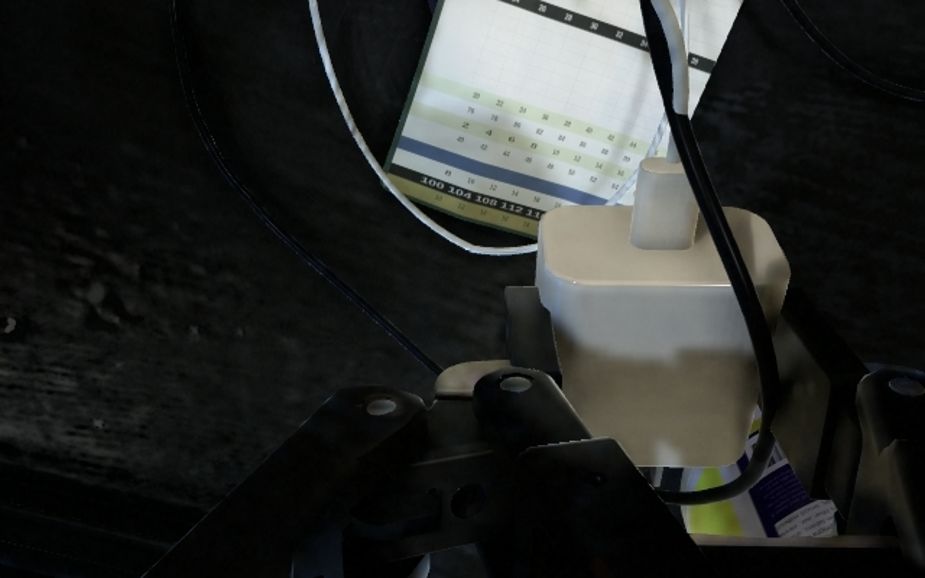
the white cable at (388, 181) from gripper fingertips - 176 millimetres
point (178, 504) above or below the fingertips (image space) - below
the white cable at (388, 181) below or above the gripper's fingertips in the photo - above
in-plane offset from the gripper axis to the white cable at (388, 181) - 64 millimetres to the left and 17 millimetres down
